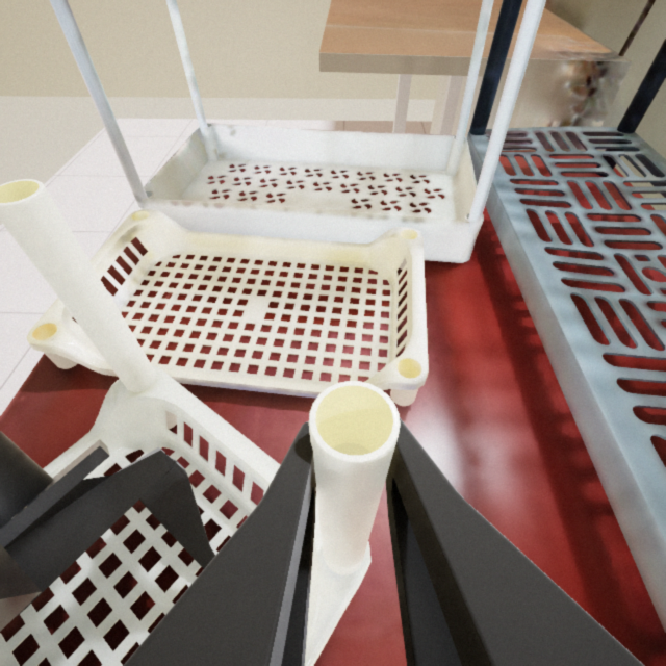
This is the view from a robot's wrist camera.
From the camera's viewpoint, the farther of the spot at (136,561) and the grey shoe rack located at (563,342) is the grey shoe rack located at (563,342).
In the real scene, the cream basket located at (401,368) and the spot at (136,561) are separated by 200 mm, point to point.
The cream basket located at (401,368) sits 281 mm from the camera.
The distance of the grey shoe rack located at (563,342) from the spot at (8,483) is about 312 mm.
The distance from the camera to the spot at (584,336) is 265 mm.
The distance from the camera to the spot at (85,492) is 154 mm.
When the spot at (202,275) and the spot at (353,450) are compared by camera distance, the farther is the spot at (202,275).
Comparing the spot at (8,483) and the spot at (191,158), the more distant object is the spot at (191,158).
